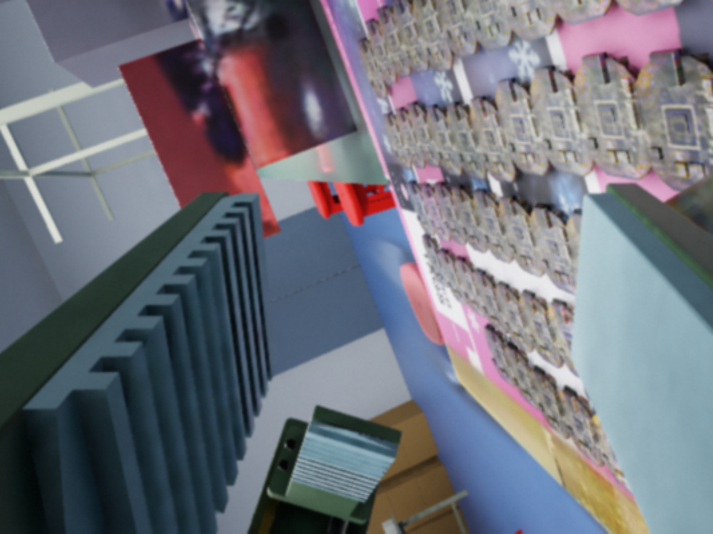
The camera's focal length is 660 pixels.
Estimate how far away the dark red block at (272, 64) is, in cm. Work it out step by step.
Physical span ≈ 17.0 cm
Edge pixels: (220, 84), (326, 44)
Span in pixels = √((326 - 220)² + (84 - 44)²) = 113 px
Depth = focal length · physical span / span in pixels = 660 · 17.0 / 113 = 99.3 cm
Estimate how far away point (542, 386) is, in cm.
54.0
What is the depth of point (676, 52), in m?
0.251
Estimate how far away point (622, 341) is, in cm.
6.5
